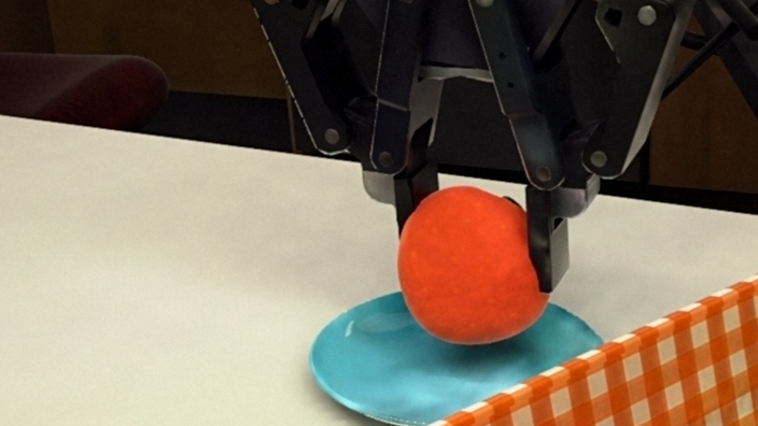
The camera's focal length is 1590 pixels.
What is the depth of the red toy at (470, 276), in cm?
51.4
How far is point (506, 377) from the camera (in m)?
0.53
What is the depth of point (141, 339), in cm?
57.1
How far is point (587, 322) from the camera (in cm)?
57.2
